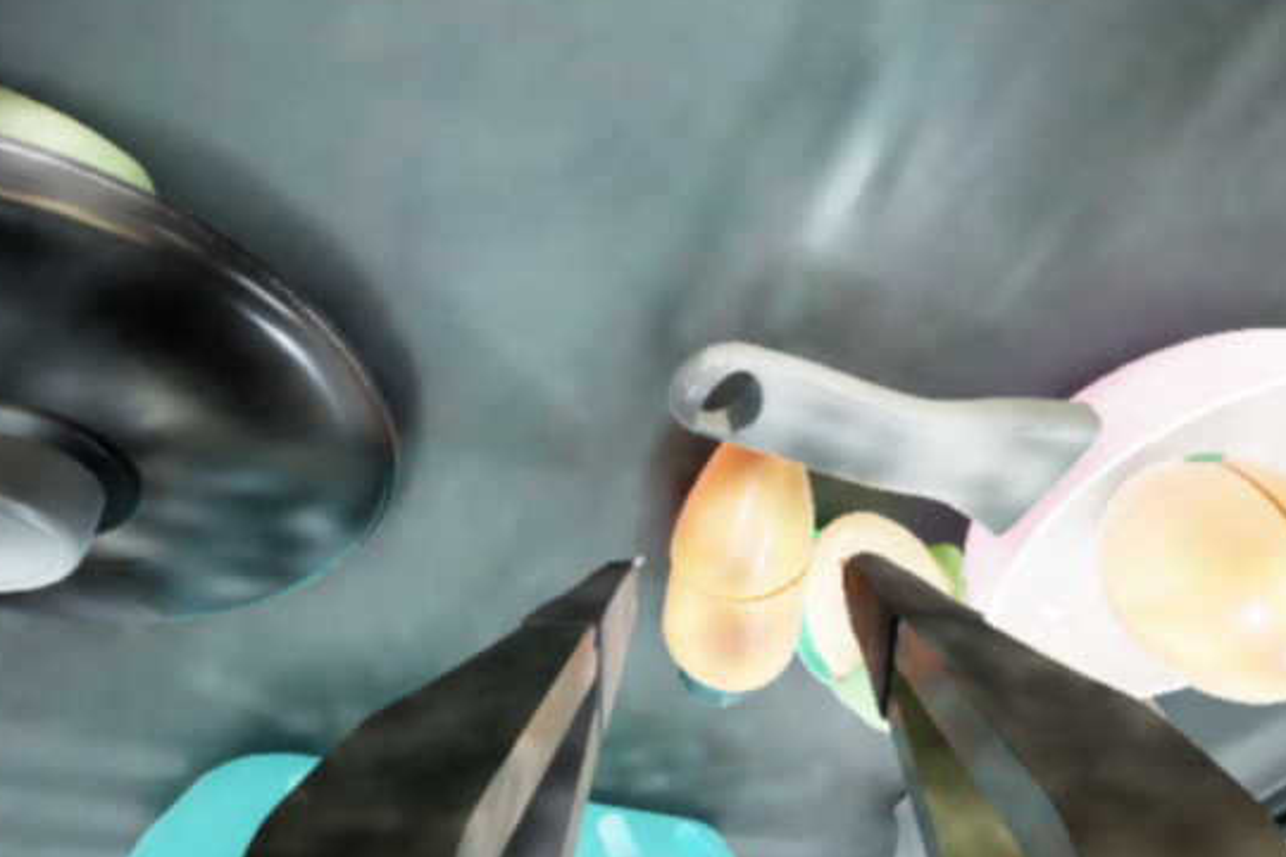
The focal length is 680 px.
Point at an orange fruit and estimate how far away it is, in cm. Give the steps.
Pixel: (1196, 524)
Opposite edges: (1200, 689), (1275, 464)
Apparent size = sqrt((1275 - 1200)^2 + (689 - 464)^2) = 237 px
Actual size ≈ 5.4 cm
Distance = focal length * actual size / apparent size = 680 * 5.4 / 237 = 15.5 cm
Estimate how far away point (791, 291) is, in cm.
14.0
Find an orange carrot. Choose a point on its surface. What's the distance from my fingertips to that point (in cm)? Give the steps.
Where the fingertips would meet: at (741, 571), depth ≈ 14.0 cm
Orange carrot: at (765, 567), depth ≈ 14.4 cm
Ahead = object depth - fingertip depth = 14.4 - 14.0 = 0.4 cm
Right of the fingertips ≈ 0.5 cm
Down from the fingertips ≈ 0.0 cm
Straight-line distance = sqrt(ahead^2 + right^2 + down^2) = sqrt(0.4^2 + 0.5^2 + 0.0^2) = 0.6 cm
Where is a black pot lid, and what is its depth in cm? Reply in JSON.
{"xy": [110, 413], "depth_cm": 11.1}
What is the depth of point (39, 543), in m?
0.108
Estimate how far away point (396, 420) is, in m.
0.143
